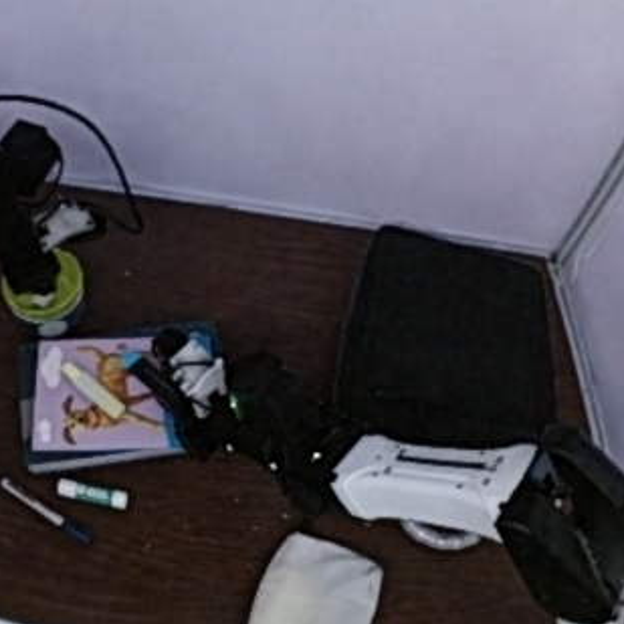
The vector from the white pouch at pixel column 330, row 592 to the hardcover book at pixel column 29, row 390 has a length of 0.439 meters.
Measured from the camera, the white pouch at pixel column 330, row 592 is 0.599 meters away.
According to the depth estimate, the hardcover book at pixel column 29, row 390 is 0.682 meters from the camera.
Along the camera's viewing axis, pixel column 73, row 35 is 0.756 meters out.
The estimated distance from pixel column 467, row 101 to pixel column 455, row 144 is 0.084 meters.
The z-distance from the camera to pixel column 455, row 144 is 0.905 meters.
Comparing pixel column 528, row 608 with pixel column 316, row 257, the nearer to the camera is pixel column 528, row 608.
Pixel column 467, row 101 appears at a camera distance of 0.838 meters.
